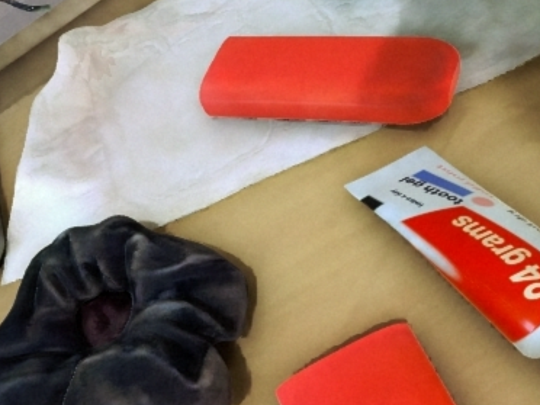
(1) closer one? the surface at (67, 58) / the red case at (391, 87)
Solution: the red case at (391, 87)
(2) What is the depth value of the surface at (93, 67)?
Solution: 263 mm
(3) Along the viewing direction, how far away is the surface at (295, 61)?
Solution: 189 mm
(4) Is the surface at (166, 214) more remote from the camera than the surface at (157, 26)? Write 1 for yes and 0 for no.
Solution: 0
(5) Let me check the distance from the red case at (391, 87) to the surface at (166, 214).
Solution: 105 mm
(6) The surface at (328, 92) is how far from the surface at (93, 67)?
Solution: 158 mm
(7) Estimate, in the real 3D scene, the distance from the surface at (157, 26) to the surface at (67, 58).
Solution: 59 mm
